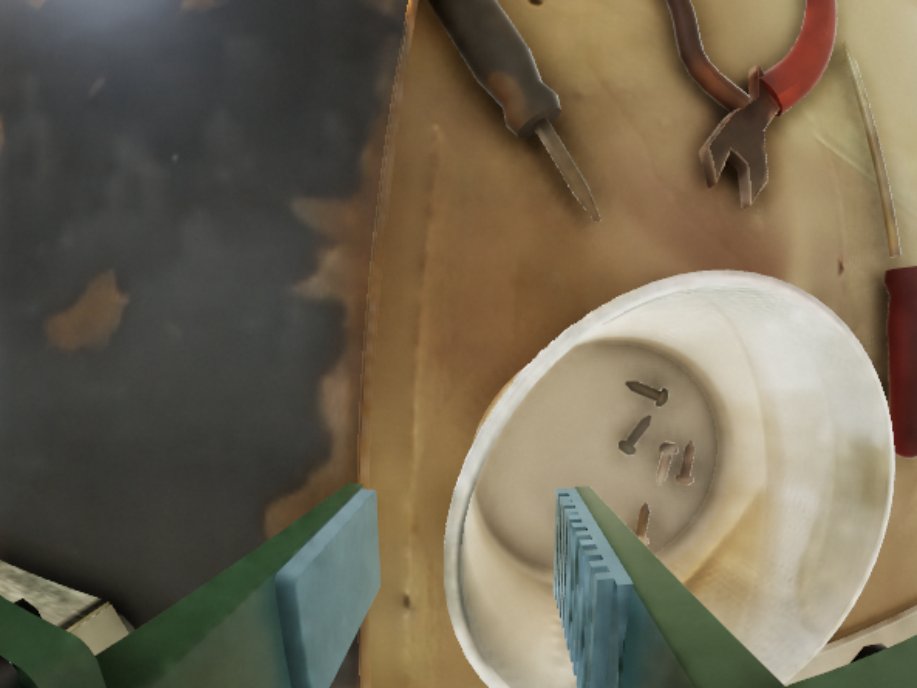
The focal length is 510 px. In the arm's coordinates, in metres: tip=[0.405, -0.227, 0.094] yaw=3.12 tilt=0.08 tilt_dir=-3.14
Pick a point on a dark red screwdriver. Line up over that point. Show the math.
Dark red screwdriver: at (906, 396)
Going straight down, the gripper lands at: (465, 520)
Error right in the image ≈ 0.185 m
Error up in the image ≈ 0.016 m
Image right, in the arm's axes = (cos(yaw), sin(yaw)) = (cos(3.12), sin(3.12)) = (-1.000, 0.022)
Image up, in the arm's axes = (-sin(yaw), cos(yaw)) = (-0.022, -1.000)
Move = error right × image right + error up × image up = 0.185 × (-1.000, 0.022) + 0.016 × (-0.022, -1.000) = (-0.185, -0.012) m
New position = tip + move = (0.405, -0.227) + (-0.185, -0.012) = (0.220, -0.239) m
Distance to move = √((-0.185)² + (-0.012)²) = 0.185 m
Already lined up (within 0.02 m)? 0.185 ≥ 0.02, so no
